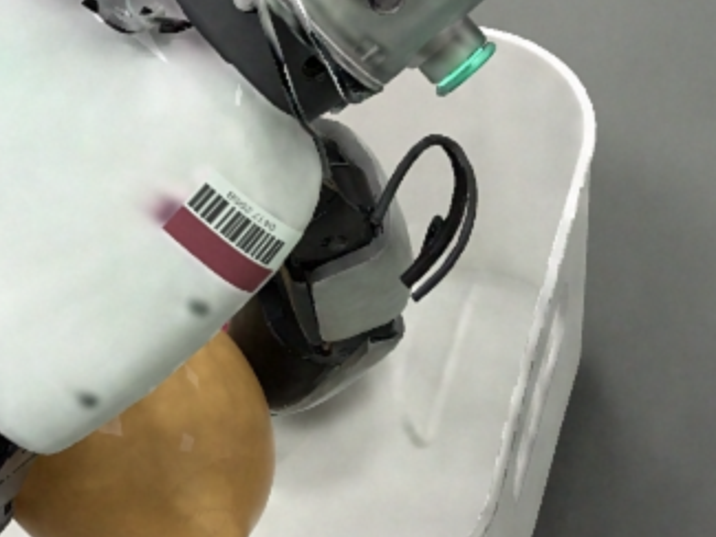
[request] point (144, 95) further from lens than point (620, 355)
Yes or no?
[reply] No.
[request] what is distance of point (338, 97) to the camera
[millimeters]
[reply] 652 mm.
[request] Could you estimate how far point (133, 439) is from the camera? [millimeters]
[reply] 732 mm.
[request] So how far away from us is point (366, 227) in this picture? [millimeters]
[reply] 695 mm.
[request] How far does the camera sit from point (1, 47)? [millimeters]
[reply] 649 mm.
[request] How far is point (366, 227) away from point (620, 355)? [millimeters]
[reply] 271 mm.
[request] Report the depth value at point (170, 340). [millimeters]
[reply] 654 mm.
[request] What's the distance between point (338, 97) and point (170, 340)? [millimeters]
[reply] 59 mm.
